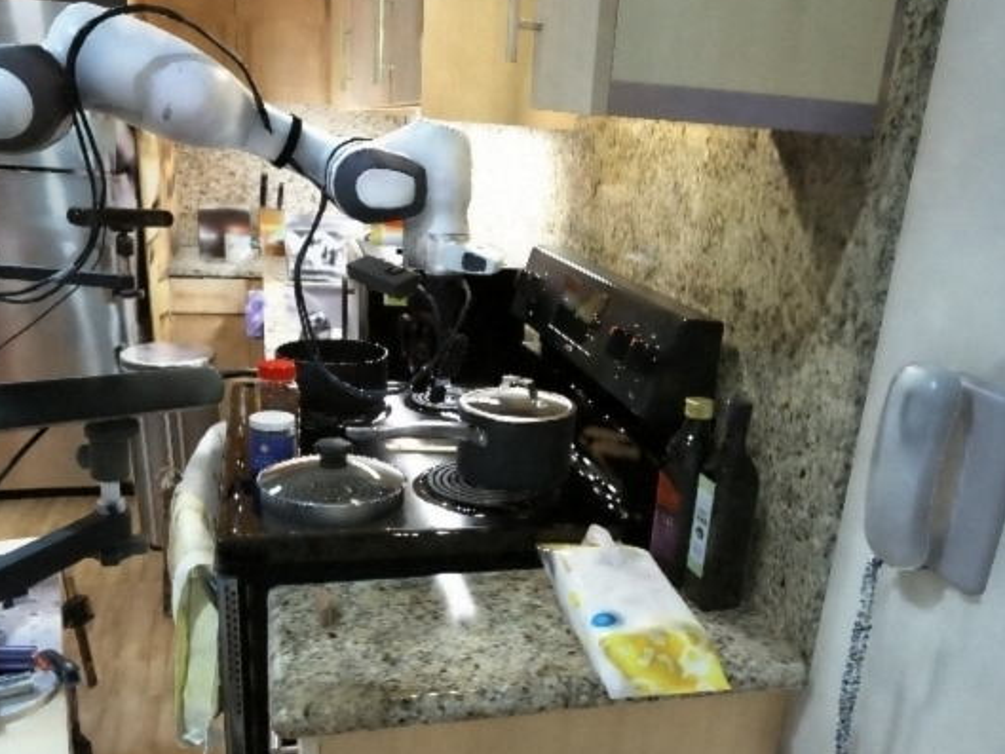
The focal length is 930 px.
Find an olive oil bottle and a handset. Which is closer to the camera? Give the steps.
Olive oil bottle: pixel (682, 468), depth: about 119.5 cm
Handset: pixel (895, 494), depth: about 84.1 cm
Depths: 84.1 < 119.5
Answer: handset
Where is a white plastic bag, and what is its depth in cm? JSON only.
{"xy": [610, 582], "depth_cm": 113.0}
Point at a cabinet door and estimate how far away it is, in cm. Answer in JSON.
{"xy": [574, 69], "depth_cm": 89.3}
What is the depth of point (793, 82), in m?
0.892
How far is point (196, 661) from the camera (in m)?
1.299
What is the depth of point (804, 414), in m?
1.086
